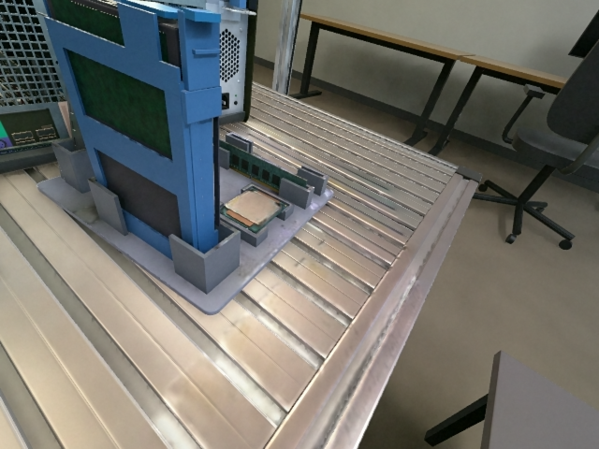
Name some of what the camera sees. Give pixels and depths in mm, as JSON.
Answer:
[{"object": "cpu", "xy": [258, 206], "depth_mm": 267}, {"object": "memory module", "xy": [255, 167], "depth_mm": 312}, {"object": "grey parts holder", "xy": [226, 273], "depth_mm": 209}]

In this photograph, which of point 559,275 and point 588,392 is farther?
point 559,275

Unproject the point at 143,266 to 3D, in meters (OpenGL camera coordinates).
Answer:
(-0.117, -0.031, -0.207)

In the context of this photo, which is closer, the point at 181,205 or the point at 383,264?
the point at 181,205

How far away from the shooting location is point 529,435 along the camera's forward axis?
45.3 cm

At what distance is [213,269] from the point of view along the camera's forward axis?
0.190m

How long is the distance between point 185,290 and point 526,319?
4.656 ft

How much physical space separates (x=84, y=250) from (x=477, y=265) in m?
1.544

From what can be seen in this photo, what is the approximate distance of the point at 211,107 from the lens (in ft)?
0.463

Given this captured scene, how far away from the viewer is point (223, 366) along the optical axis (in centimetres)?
17.4

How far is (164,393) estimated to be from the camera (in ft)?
0.501

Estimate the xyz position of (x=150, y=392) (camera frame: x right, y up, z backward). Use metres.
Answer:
(-0.085, -0.095, -0.157)

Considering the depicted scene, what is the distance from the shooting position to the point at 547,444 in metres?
0.447

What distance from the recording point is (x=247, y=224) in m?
0.247

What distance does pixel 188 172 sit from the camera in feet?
0.500

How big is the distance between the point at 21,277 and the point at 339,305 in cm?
22.5

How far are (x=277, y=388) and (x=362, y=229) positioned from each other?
0.183 metres

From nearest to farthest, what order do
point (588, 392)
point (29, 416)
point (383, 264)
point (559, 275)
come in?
point (29, 416) < point (383, 264) < point (588, 392) < point (559, 275)
